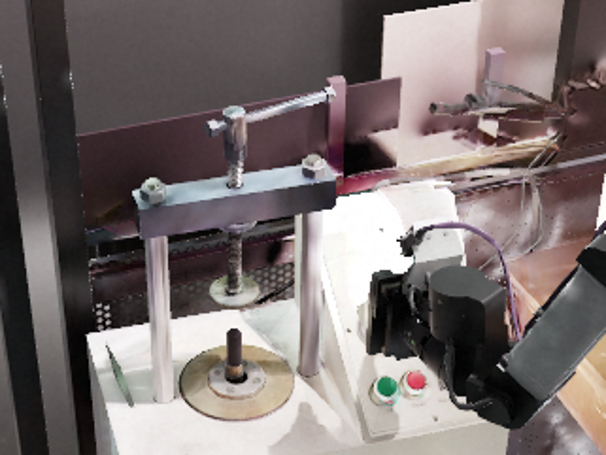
[request] Tell me the distance between the camera and the point at (168, 202). (Unit: cm)
[reply] Along the camera's viewing axis, the point at (168, 202) is 150 cm out.
[request] Roughly how far is the point at (463, 178) from the point at (168, 202) in the actual scene in cm?
[reply] The distance from the point at (463, 178) to the point at (168, 202) is 52 cm.
[request] Distance from camera: which is greater, the point at (463, 178) or the point at (555, 293)?
[reply] Of the point at (463, 178) and the point at (555, 293), the camera is farther from the point at (463, 178).
[request] Given the point at (495, 414) and the point at (329, 289), return the one farther from the camera.
[reply] From the camera's viewpoint, the farther of the point at (495, 414) and the point at (329, 289) is the point at (329, 289).
